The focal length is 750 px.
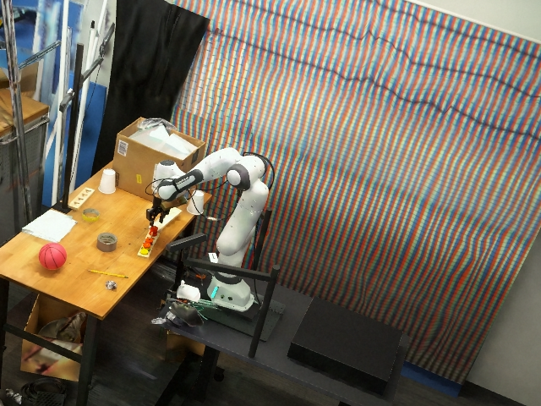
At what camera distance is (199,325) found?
10.918ft

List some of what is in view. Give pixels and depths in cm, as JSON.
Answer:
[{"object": "white cup", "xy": [110, 174], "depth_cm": 386.4}, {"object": "wooden board", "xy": [76, 201], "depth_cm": 373.4}, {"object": "gray tape", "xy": [104, 245], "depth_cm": 346.1}, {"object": "white folded cloth", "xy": [54, 227], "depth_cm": 352.1}, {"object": "pink basketball", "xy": [51, 256], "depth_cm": 321.7}]

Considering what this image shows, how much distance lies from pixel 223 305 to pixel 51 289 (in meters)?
0.772

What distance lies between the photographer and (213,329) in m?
3.391

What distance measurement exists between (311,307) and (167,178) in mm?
902

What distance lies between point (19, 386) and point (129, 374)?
566 mm

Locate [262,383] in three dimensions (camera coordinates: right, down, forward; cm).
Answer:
(-4.5, 100.6, 418.8)

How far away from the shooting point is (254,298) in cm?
362.1

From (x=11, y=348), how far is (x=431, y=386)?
94.73 inches

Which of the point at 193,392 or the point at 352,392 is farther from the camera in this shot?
the point at 193,392

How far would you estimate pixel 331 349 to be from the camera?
3.312 metres

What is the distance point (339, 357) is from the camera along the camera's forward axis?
10.764 feet

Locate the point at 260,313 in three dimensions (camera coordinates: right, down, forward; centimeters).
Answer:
(-4.1, 46.4, 316.0)

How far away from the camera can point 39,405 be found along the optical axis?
3636mm

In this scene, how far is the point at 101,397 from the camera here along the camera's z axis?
12.620ft

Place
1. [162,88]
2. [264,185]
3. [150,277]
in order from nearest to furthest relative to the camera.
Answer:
[264,185] < [162,88] < [150,277]

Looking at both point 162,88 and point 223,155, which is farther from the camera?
point 162,88

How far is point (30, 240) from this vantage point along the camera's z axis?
3428mm
